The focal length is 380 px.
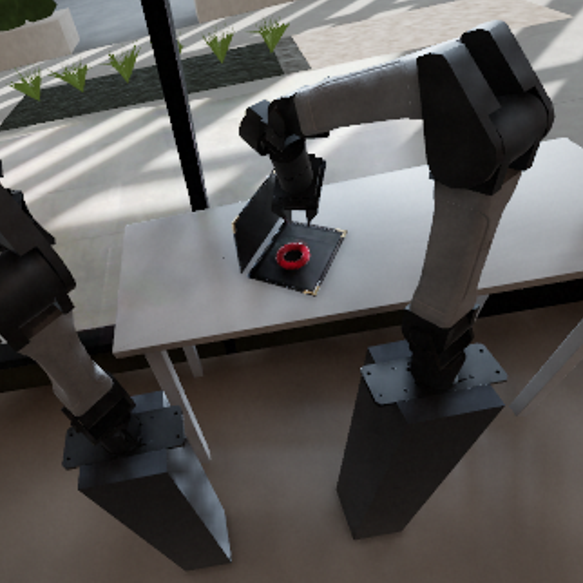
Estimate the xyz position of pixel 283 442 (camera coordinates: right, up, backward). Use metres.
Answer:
(-0.058, -0.534, -1.355)

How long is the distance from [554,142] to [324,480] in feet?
3.774

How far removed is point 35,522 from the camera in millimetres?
1109

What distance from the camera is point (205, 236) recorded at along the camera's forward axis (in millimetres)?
975

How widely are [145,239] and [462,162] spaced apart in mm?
792

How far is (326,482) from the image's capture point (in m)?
1.276

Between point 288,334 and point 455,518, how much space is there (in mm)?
768

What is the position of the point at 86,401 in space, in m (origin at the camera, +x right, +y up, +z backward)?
(-0.269, -0.143, -0.440)

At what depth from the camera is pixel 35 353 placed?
319mm

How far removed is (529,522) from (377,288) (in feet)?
2.947

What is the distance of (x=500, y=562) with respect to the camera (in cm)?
117.3

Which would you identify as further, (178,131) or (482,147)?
(178,131)

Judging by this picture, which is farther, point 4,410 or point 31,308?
point 4,410

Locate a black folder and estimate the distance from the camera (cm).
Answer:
[324, 238], 95.2 cm

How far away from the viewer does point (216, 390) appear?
1.483m

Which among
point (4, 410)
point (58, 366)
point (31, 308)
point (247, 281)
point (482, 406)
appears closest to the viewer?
point (31, 308)

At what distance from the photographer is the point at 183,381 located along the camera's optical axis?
4.936 ft

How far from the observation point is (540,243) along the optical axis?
3.057 ft
